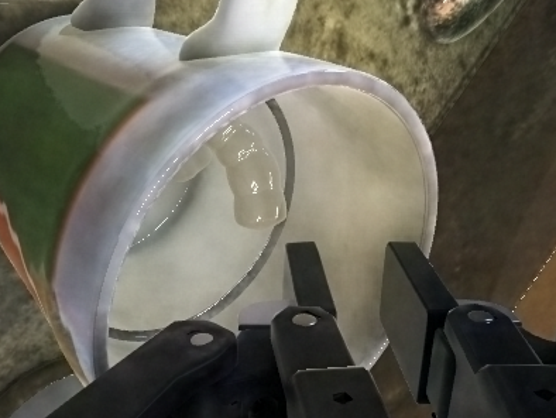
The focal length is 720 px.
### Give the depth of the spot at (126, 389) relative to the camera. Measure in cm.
about 10.6 cm

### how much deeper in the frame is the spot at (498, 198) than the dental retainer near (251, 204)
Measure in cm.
about 10.6 cm

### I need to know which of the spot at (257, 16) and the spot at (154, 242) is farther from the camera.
the spot at (154, 242)

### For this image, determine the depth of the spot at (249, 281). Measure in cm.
about 21.1 cm

